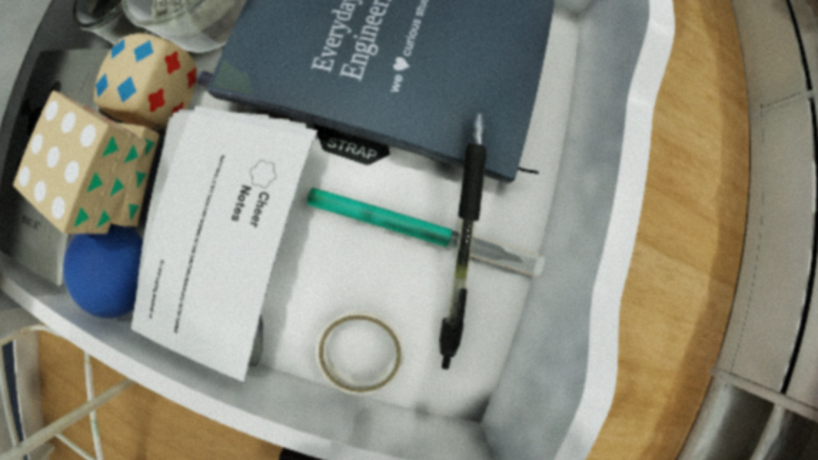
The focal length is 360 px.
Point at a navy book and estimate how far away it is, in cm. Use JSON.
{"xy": [336, 59], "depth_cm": 17.7}
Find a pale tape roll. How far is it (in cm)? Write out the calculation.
Location: (373, 386)
Endpoints: (316, 352), (404, 352)
Size in pixels = 404 − 316 = 88 px
Physical size ≈ 4.7 cm
Distance = focal length × physical size ÷ size in pixels = 360 × 4.7 ÷ 88 = 19.2 cm
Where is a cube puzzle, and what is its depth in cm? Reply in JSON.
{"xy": [87, 177], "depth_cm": 12.7}
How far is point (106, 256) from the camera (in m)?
0.160
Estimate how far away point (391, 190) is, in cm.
20.7
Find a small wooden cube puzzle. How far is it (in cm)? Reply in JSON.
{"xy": [143, 87], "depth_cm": 15.7}
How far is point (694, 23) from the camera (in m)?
0.666
